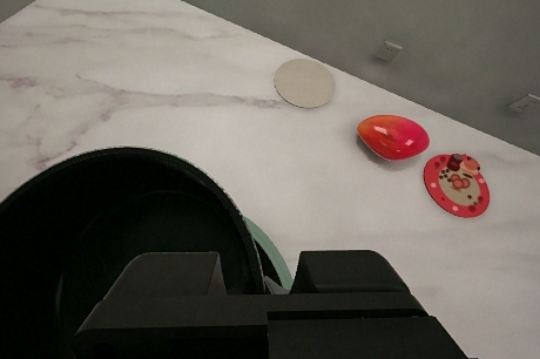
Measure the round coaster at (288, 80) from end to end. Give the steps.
Actual span ≈ 12.0 cm
Edge pixels: (274, 83), (334, 83)
Apparent span = 334 - 274 = 60 px
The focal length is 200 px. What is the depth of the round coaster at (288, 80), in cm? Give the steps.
Distance = focal length × actual span / apparent span = 200 × 12.0 / 60 = 40.0 cm
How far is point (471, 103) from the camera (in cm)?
105.6
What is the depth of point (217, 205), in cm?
19.6
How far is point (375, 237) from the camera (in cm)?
30.7
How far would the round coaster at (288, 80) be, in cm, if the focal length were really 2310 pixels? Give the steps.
Distance = focal length × actual span / apparent span = 2310 × 12.0 / 60 = 462.0 cm
